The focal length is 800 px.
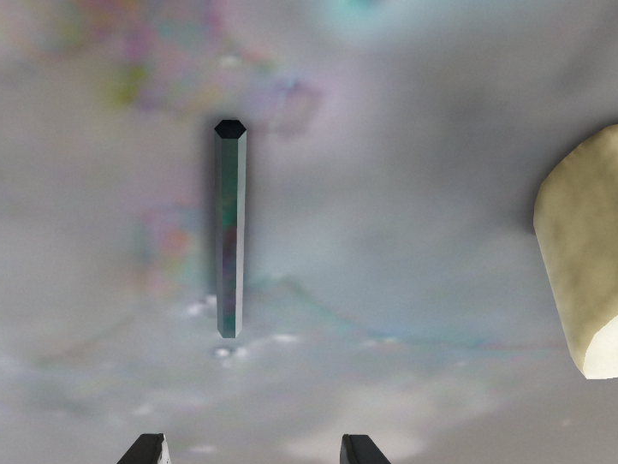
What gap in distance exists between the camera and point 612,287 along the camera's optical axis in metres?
0.185

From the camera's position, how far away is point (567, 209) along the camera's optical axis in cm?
20.7

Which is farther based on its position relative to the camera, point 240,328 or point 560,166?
point 240,328

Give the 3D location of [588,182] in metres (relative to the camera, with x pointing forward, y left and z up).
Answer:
(0.203, -0.069, 0.012)

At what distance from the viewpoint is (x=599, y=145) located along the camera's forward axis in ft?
0.672

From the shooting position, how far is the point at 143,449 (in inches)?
5.47

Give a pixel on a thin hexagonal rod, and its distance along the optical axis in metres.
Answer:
[226,294], 0.241 metres

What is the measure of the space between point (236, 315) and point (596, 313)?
108 millimetres

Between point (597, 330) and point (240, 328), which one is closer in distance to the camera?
point (597, 330)

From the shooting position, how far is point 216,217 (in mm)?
219

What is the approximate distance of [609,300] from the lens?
0.607 feet

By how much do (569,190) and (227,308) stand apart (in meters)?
0.104

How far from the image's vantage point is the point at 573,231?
0.202m

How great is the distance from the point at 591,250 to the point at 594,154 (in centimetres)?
2.6

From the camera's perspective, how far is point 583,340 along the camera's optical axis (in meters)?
0.194

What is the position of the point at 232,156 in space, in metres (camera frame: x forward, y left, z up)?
(0.199, 0.019, 0.019)

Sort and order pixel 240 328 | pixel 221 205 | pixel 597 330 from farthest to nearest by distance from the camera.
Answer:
pixel 240 328, pixel 221 205, pixel 597 330
